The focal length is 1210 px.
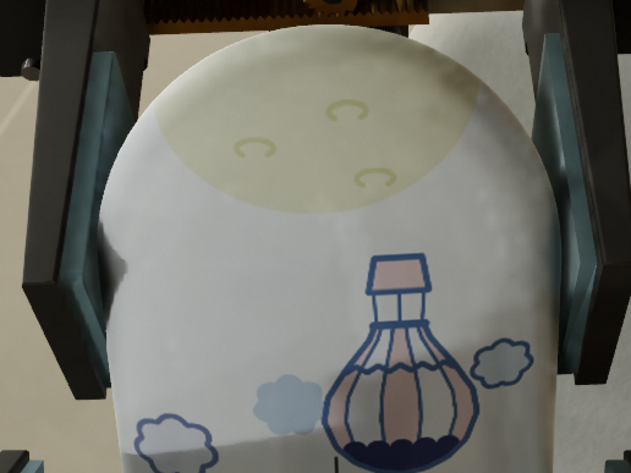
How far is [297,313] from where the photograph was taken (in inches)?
5.86

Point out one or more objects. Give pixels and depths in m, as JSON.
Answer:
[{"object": "white computer mouse", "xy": [420, 235], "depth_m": 0.145}]

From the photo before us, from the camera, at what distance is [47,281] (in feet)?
0.479

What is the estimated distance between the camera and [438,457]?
6.22 inches

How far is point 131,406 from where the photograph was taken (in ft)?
0.523

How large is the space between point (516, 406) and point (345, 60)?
0.051 metres

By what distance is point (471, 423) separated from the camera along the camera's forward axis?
15.6cm

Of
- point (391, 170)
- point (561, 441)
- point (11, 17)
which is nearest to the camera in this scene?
point (391, 170)

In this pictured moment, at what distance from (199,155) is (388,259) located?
2.6cm

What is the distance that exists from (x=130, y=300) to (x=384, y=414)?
3.5 centimetres

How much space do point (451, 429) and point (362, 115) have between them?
0.044m

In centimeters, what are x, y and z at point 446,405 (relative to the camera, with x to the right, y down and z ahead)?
(1.7, 2.1, 15.5)

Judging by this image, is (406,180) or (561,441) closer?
(406,180)

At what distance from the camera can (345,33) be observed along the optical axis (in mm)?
143

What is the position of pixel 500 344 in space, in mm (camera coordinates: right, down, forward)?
(23, 14, 152)

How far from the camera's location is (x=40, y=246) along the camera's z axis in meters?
0.149

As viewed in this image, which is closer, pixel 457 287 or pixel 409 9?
pixel 457 287

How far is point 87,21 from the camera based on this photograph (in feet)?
0.560
